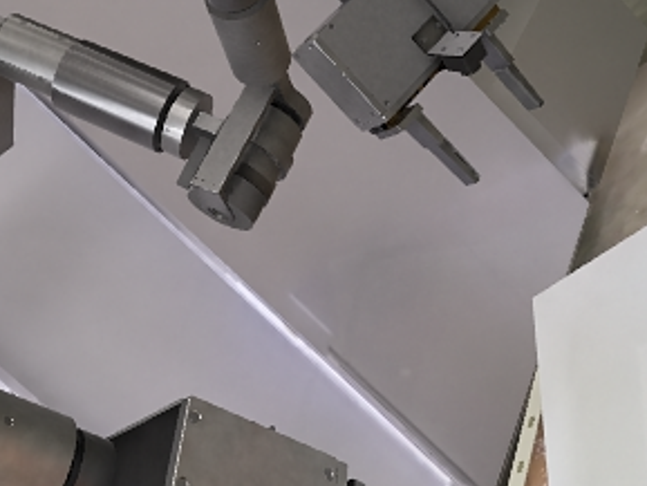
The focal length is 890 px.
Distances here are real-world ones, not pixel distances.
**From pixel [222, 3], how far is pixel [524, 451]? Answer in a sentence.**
I'd say 415 mm.

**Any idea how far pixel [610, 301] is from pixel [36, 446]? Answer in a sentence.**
They're about 314 mm apart.

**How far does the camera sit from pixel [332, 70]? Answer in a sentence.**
I'd estimate 649 mm.

